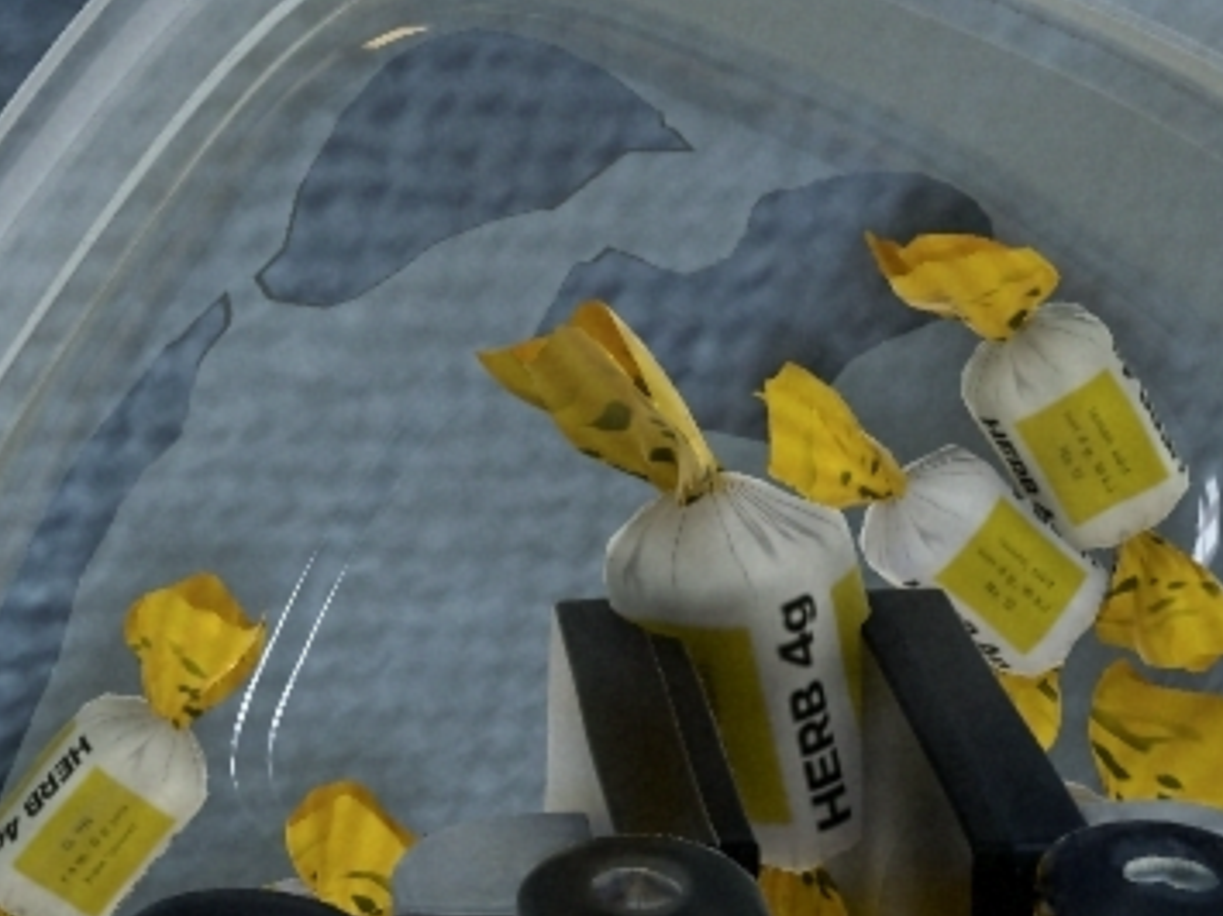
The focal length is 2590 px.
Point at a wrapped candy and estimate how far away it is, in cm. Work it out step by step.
Location: (1080, 394)
Endpoints: (955, 234), (1211, 664)
Apparent size = sqrt((1211 - 955)^2 + (664 - 234)^2) = 500 px
Physical size ≈ 5.2 cm
Distance = focal length * physical size / apparent size = 2590 * 5.2 / 500 = 26.9 cm
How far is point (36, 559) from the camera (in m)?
0.26
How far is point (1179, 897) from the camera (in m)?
0.12
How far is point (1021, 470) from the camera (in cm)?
25.9
